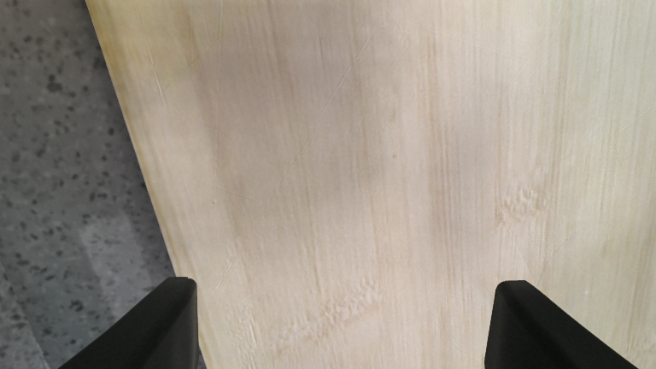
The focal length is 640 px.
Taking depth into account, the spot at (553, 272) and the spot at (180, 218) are 131 mm apart.
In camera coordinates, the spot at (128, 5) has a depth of 138 mm.
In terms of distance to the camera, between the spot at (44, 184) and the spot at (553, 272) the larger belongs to the spot at (553, 272).
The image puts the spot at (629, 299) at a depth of 243 mm.
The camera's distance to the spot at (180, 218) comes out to 167 mm.
